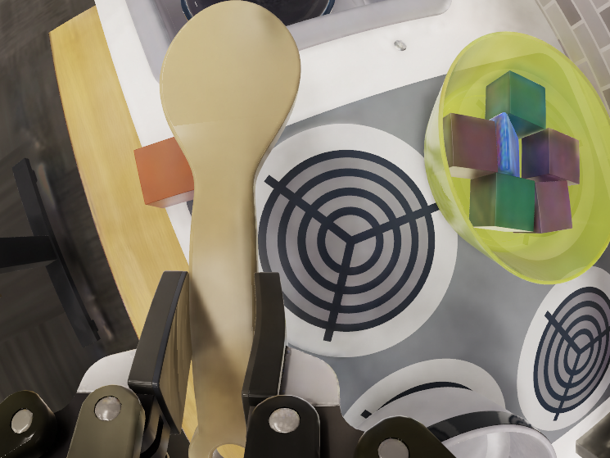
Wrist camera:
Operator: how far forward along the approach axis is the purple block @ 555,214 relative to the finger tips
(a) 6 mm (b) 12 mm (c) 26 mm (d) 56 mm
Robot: d
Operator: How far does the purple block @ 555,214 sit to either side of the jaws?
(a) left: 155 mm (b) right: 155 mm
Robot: b
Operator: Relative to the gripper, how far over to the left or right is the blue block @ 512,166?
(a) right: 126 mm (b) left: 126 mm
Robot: a
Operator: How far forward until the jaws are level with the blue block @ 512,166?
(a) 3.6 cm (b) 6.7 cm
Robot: b
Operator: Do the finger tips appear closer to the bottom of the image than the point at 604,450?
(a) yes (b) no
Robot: b
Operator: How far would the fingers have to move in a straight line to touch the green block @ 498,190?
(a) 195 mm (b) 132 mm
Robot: b
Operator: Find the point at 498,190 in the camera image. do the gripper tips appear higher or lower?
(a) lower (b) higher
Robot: a
